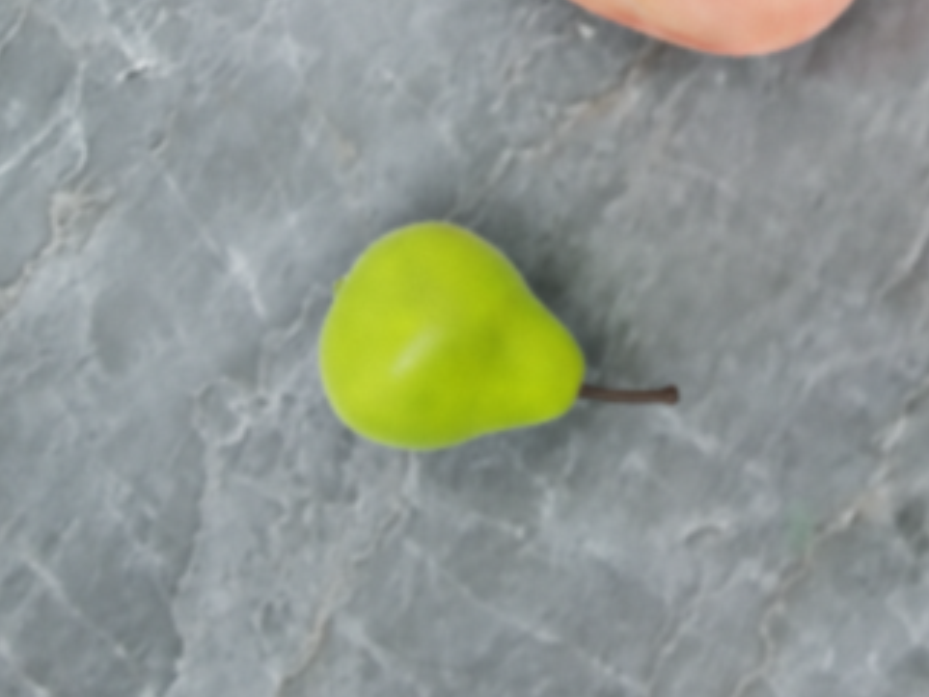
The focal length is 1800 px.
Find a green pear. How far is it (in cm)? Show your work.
Pixel: (426, 296)
Edge pixels: (471, 231), (508, 428)
Apparent size = sqrt((508 - 471)^2 + (428 - 231)^2) = 200 px
Physical size ≈ 2.7 cm
Distance from the camera = focal length * physical size / apparent size = 1800 * 2.7 / 200 = 24.3 cm
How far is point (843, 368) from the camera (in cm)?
23.5
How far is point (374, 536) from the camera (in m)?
0.26
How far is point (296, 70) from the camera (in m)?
0.27
